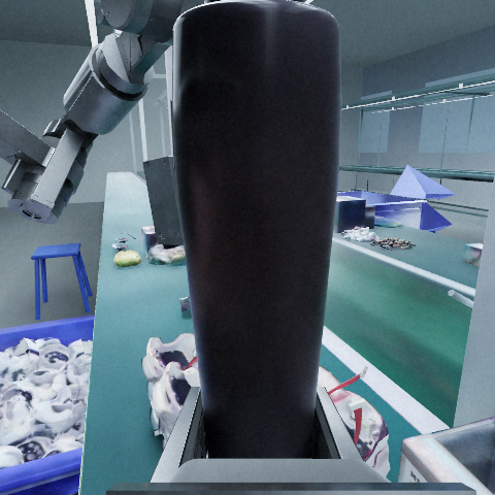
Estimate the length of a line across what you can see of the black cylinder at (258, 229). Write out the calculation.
True size ≈ 3.8 cm
Edges: (181, 229), (333, 229)
Size in the image = 333 − 181 = 152 px
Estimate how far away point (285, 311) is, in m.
0.090
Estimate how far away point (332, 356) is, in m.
0.647
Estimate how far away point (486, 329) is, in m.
0.372
